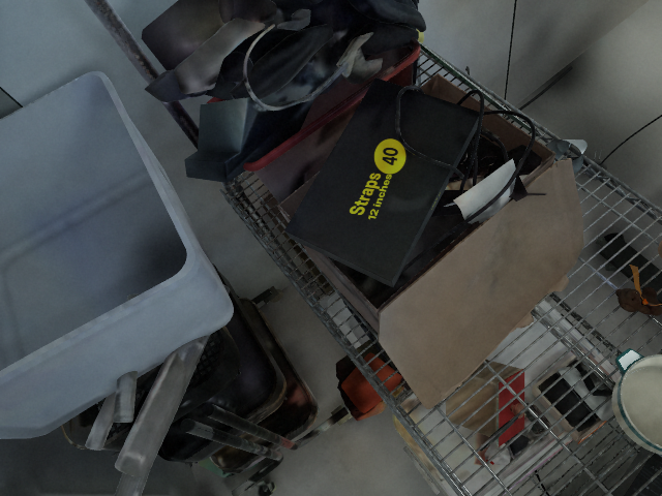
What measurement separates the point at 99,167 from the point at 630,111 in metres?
1.671

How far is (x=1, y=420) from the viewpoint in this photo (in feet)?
2.171

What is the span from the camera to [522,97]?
179.9cm

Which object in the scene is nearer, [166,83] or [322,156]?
[166,83]

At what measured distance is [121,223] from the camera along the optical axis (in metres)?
0.916

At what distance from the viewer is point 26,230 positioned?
90.8 cm

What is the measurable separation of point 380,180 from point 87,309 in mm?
554

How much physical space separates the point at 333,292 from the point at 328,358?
0.317m

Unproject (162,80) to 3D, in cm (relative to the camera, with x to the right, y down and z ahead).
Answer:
(-22.6, -22.6, 67.0)

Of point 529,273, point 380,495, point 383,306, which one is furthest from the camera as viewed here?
point 380,495

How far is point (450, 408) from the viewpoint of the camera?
37.16 inches

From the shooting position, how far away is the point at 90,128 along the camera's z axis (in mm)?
838

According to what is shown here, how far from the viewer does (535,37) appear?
1.572 m

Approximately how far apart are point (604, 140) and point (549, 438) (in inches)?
42.24

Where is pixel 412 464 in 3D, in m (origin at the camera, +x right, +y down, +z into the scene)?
(0.224, 0.599, 1.381)

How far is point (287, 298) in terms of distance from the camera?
1.689 m

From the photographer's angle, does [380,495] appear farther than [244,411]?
Yes

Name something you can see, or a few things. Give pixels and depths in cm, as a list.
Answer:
- flat black box (362, 230): 62.8 cm
